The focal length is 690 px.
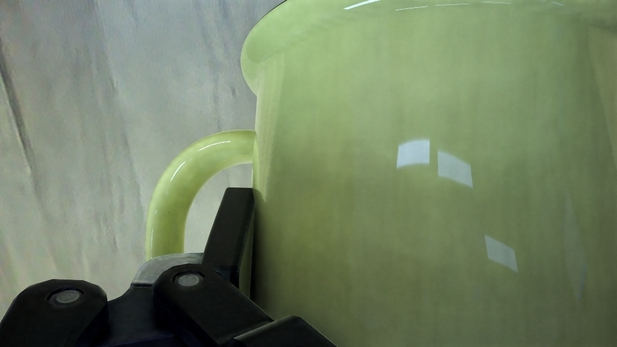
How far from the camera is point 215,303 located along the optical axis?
107 mm

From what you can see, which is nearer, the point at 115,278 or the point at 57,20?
the point at 57,20

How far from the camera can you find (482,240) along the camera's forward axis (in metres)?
0.11

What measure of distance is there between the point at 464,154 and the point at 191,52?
0.17 metres

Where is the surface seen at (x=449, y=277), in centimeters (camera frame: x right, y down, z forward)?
(2.3, 1.7, 11.3)

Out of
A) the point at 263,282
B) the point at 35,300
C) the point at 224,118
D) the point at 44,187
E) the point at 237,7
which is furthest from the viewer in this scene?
the point at 44,187

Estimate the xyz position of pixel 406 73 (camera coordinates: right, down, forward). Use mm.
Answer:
(18, -18, 125)

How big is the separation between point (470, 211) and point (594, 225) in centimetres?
2.3

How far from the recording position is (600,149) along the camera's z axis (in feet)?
0.41

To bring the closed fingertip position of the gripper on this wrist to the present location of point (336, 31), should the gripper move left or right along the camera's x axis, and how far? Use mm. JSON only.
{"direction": "left", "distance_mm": 25}

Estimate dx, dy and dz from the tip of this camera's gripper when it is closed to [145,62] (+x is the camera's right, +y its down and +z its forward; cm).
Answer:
(-9.4, -5.2, 9.8)

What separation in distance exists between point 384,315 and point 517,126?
40 mm

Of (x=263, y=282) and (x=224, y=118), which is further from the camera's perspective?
(x=224, y=118)

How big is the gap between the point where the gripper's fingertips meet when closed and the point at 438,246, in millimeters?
56

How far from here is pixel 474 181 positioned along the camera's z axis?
117 mm

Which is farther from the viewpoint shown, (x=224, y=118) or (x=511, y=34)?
(x=224, y=118)

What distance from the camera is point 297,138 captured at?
0.443 ft

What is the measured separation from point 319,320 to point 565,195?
47 millimetres

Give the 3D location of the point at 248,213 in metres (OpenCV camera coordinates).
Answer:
(-0.012, 0.008, 0.141)

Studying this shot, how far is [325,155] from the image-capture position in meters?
0.13

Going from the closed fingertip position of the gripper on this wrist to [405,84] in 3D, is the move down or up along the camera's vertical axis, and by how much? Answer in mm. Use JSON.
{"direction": "up", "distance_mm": 25}

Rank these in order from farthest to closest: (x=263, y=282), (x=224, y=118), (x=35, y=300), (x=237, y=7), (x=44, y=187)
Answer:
(x=44, y=187), (x=224, y=118), (x=237, y=7), (x=263, y=282), (x=35, y=300)

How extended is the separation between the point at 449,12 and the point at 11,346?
0.298ft

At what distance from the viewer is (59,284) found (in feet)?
0.36

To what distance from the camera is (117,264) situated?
0.32 m

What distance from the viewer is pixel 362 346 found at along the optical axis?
0.12m

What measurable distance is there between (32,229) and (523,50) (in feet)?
0.86
